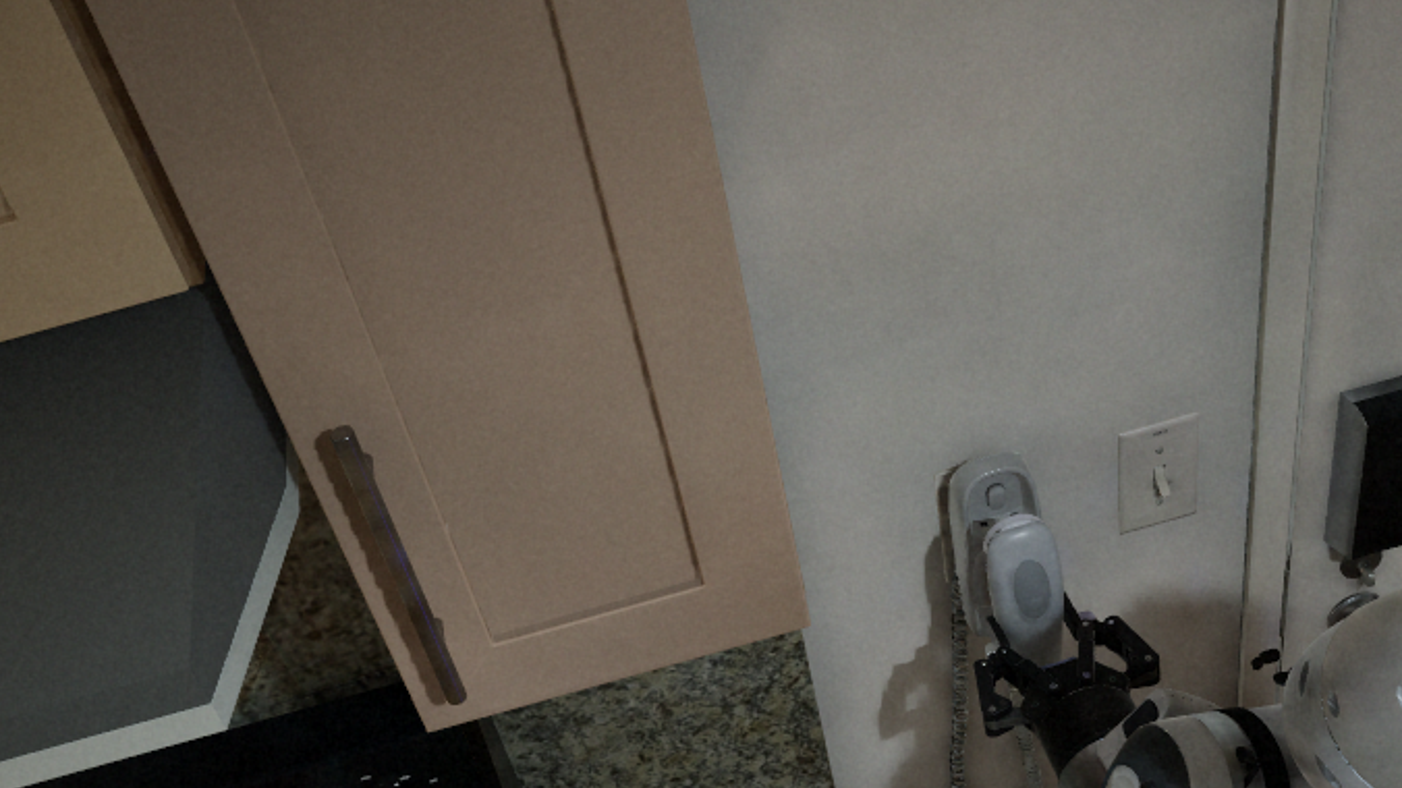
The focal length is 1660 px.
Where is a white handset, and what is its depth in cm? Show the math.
Position in the image: (1019, 592)
Endpoints: (989, 595), (1063, 586)
Span in the image = √((1063 − 989)² + (595 − 586)²) = 75 px
True span ≈ 5.7 cm
Depth = focal length × true span / span in the image = 1660 × 5.7 / 75 = 126.2 cm
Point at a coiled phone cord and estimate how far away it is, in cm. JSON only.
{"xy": [1023, 743], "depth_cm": 159.3}
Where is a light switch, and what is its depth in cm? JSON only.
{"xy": [1154, 446], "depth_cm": 138.8}
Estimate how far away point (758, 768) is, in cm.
154.4
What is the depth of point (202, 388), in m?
0.781
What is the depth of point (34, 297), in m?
0.771
